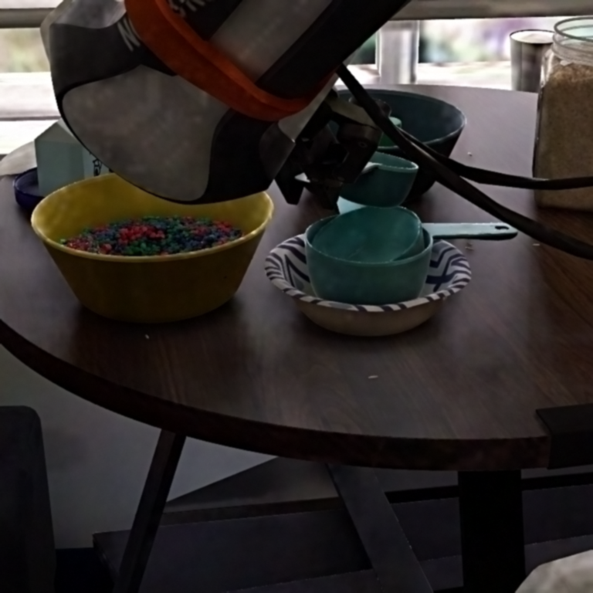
range to the spot at pixel 284,329 (inches): 34.3
depth of the spot at pixel 129,360 (inches): 32.7
lens-to-spot at pixel 539,563 distance (inches): 51.0
the striped dish at pixel 279,261 z-depth (inches): 35.1
dist the spot at pixel 539,563 to the striped dish at pixel 279,261 (inches): 22.7
distance from camera to the spot at pixel 226,441 (inches): 30.5
Euclidean distance the spot at pixel 266,347 to the spot at pixel 284,329 (inches): 1.2
